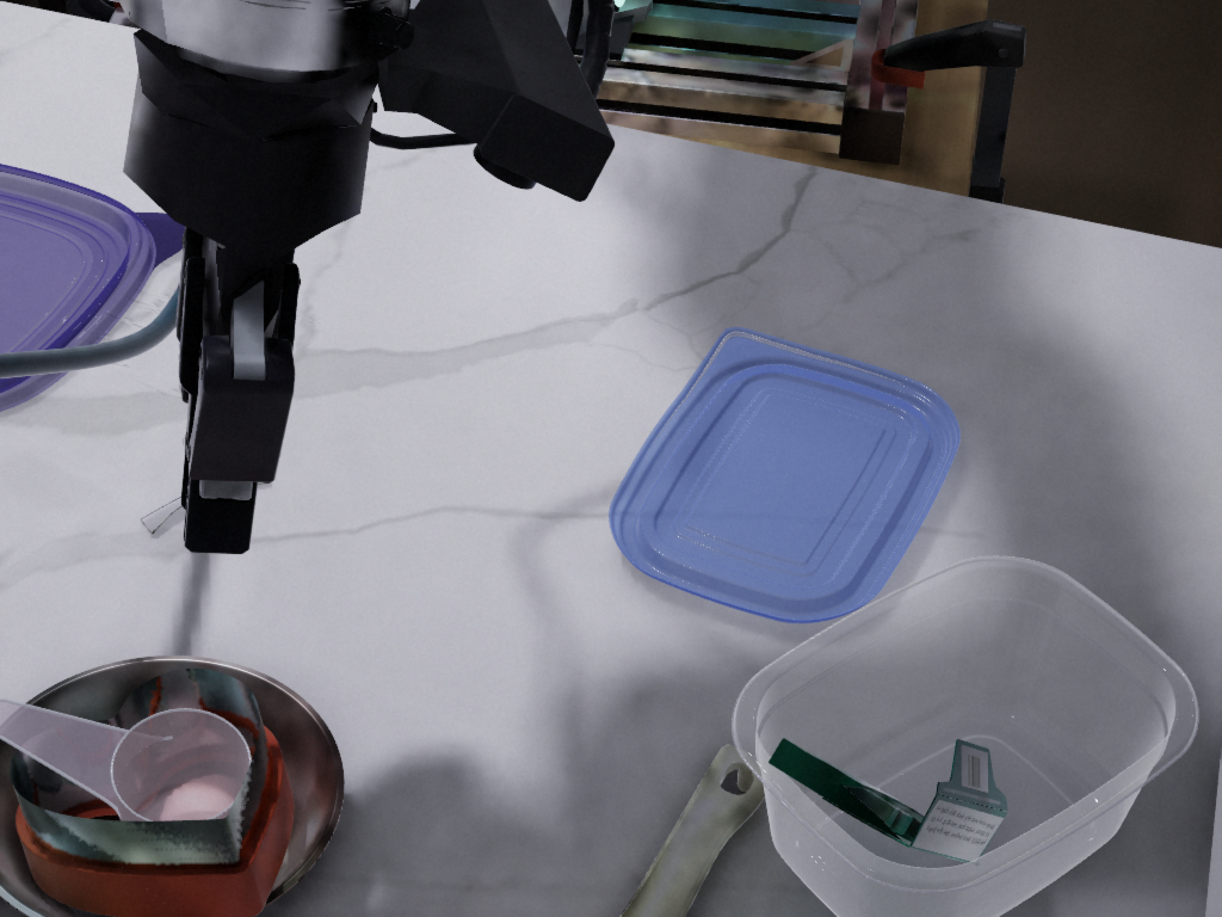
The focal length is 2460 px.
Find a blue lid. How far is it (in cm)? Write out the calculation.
Pixel: (746, 521)
Opposite edges: (661, 417), (911, 542)
Size in pixels = sqrt((911 - 661)^2 + (542 - 417)^2) = 280 px
Real size ≈ 12.3 cm
Depth = focal length * real size / size in pixels = 2460 * 12.3 / 280 = 108.1 cm
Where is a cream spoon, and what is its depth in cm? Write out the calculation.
Pixel: (711, 816)
Opposite edges: (673, 828), (717, 855)
Size in pixels = sqrt((717 - 673)^2 + (855 - 828)^2) = 52 px
Real size ≈ 1.9 cm
Depth = focal length * real size / size in pixels = 2460 * 1.9 / 52 = 89.9 cm
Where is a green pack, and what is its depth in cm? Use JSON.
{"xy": [980, 820], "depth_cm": 85.3}
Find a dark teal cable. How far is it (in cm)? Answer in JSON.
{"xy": [137, 345], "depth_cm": 95.5}
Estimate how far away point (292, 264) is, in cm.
77.6
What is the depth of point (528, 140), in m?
0.719
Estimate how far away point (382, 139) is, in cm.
93.8
